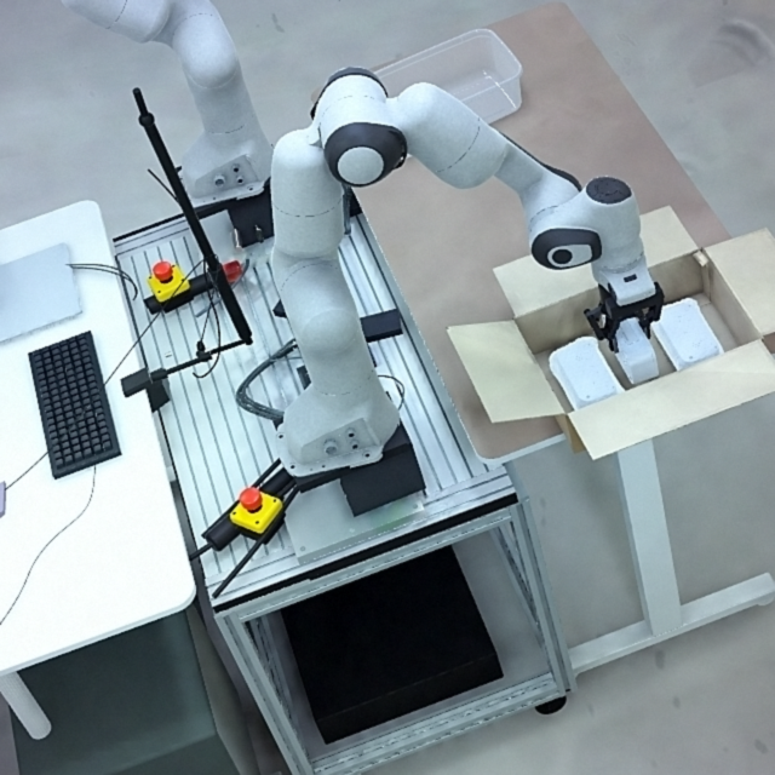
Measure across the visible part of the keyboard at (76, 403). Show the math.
True size ≈ 13.7 cm
Opposite edges: (40, 413), (107, 396)
Size in the image = √((107 − 40)² + (413 − 396)²) = 69 px
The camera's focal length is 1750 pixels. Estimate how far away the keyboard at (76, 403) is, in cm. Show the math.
Distance = focal length × true size ÷ size in the image = 1750 × 13.7 ÷ 69 = 347.5 cm
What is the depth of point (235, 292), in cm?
364.6
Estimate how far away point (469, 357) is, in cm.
294.8
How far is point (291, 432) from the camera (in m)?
3.015
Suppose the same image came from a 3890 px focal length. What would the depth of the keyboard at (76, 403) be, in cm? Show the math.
Distance = focal length × true size ÷ size in the image = 3890 × 13.7 ÷ 69 = 772.4 cm
